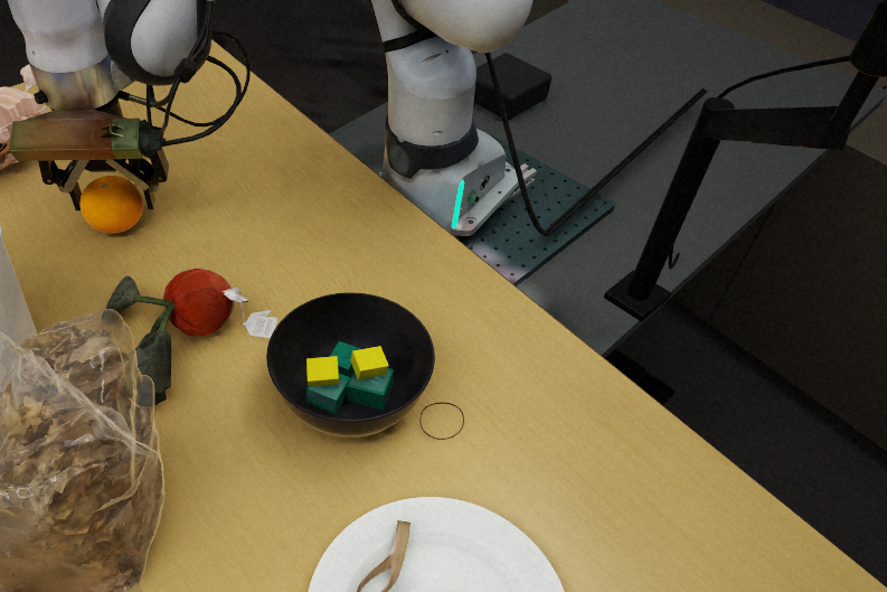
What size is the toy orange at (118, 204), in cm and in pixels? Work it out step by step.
True size: about 7.5 cm
Opposite edges: (80, 204), (142, 204)
Apparent size = 142 - 80 = 62 px
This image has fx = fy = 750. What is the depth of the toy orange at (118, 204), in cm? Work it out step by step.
Distance from the camera = focal length * true size / apparent size = 750 * 7.5 / 62 = 90.7 cm
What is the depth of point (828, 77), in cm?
141.2
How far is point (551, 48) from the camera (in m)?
1.49
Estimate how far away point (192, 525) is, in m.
0.71
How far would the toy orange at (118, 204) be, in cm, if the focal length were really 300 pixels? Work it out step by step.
Distance from the camera = focal length * true size / apparent size = 300 * 7.5 / 62 = 36.3 cm
